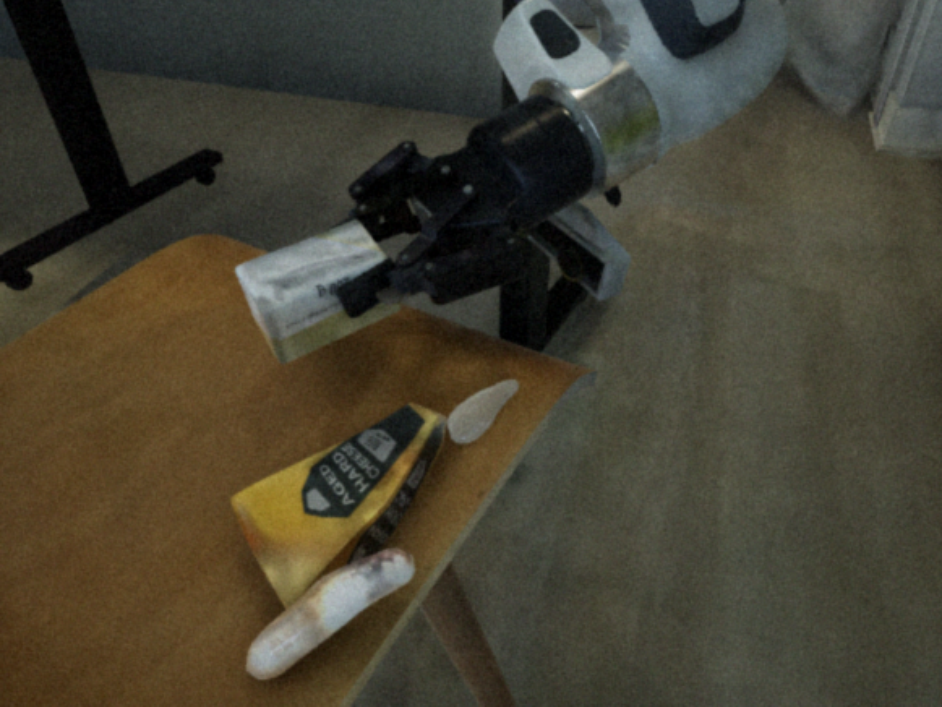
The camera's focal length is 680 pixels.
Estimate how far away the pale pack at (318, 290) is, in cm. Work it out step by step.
True size ≈ 7.1 cm
Endpoints: (254, 317), (371, 269)
Size in the image = sqrt((371 - 254)^2 + (317 - 269)^2) = 126 px
Depth = focal length * true size / size in the image = 680 * 7.1 / 126 = 38.3 cm
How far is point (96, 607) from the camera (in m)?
0.325
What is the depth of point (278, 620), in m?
0.283
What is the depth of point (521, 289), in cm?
108.9
